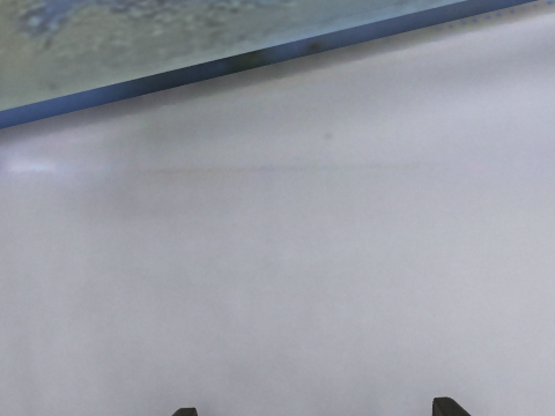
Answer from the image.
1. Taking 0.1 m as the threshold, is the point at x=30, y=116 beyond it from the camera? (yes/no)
yes
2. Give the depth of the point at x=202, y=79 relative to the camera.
0.177 m
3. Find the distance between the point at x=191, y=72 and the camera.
0.173 m
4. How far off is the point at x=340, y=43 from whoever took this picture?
0.177 m
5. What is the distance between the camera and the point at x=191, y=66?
0.171 m
